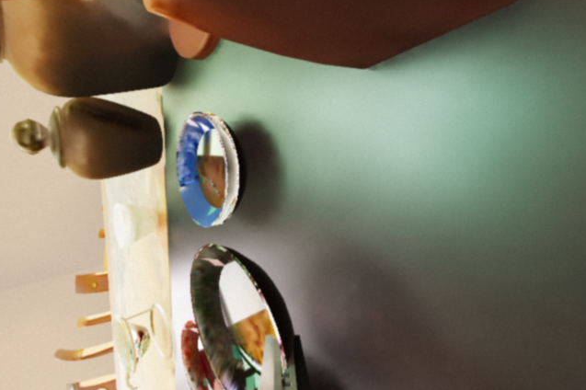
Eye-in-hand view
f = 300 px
The left/right displacement of the tea strainer at (129, 367) relative to the tool tip is 188 mm left.
Right now, the small white cup at (123, 228) is 329 mm from the gripper tips.
Only counting the approach direction, the bright blue tea cup at (197, 166) is forward of the fingertip plane by 130 mm.
